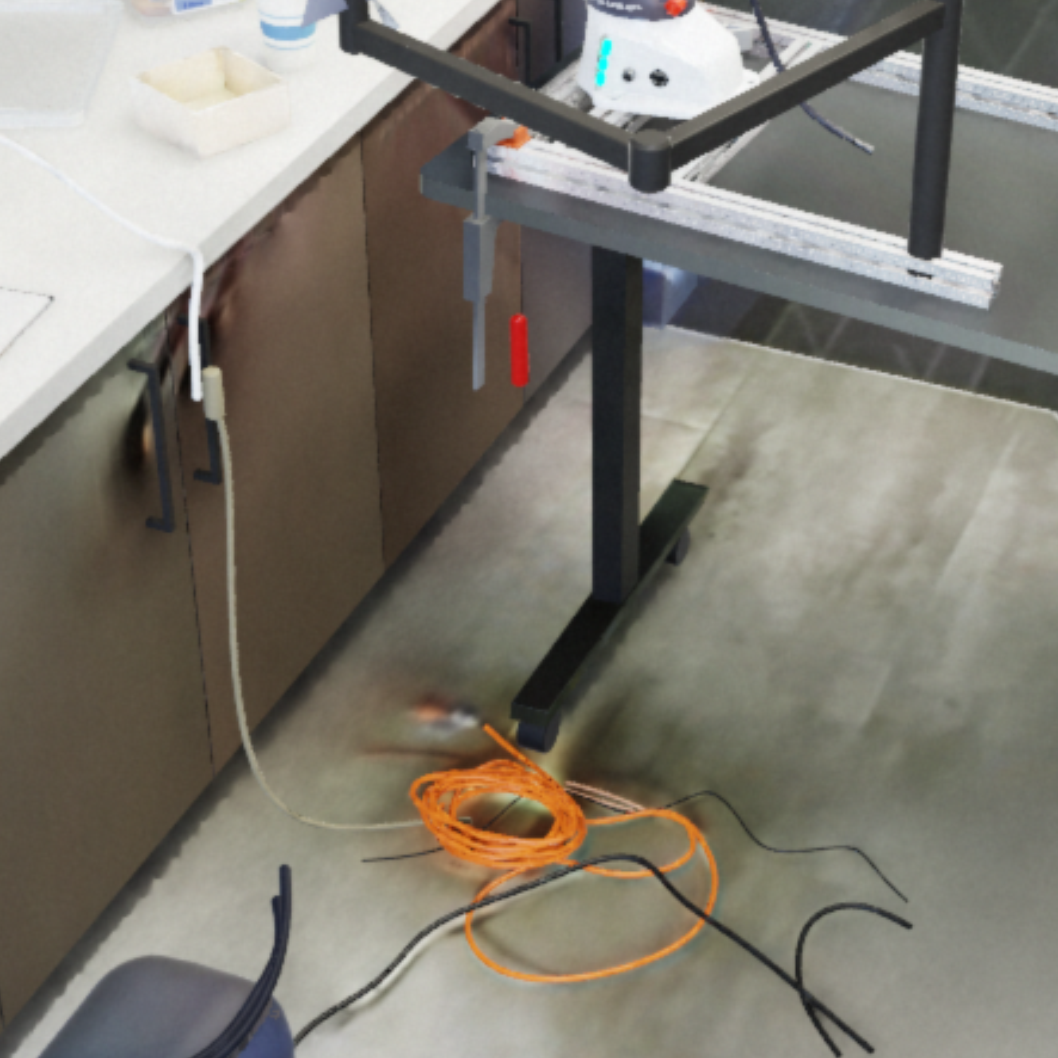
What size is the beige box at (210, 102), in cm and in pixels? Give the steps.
Real size ≈ 17.1 cm
Opposite edges: (143, 126), (281, 78)
Apparent size = √((281 - 143)² + (126 - 78)²) = 146 px
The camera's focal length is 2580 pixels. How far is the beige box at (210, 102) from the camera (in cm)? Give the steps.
Distance = focal length × real size / apparent size = 2580 × 17.1 / 146 = 302.2 cm
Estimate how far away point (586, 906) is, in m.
3.21
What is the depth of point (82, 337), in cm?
266.4
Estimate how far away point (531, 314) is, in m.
3.90
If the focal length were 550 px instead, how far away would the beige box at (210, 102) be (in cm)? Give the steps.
Distance = focal length × real size / apparent size = 550 × 17.1 / 146 = 64.4 cm
